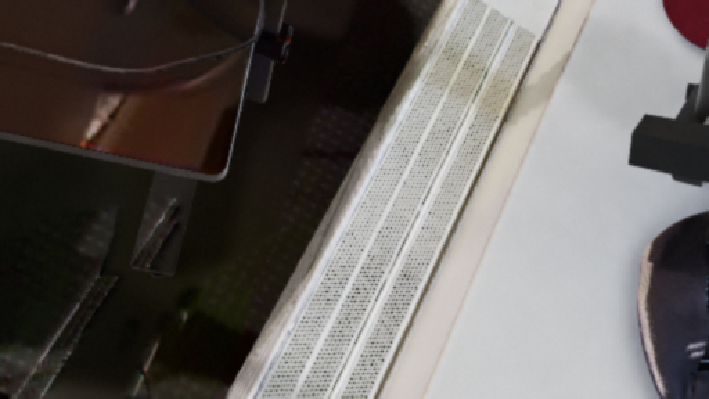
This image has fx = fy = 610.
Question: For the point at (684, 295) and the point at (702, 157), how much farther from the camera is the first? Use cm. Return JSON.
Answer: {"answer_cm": 12.4}

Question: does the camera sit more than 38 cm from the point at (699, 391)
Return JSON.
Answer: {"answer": true}

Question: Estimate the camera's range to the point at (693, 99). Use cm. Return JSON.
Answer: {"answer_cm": 46.3}

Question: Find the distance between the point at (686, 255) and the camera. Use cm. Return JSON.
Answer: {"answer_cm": 49.8}

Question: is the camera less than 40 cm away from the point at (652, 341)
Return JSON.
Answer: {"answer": false}

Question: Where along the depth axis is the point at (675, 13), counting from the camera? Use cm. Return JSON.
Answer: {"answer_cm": 62.6}

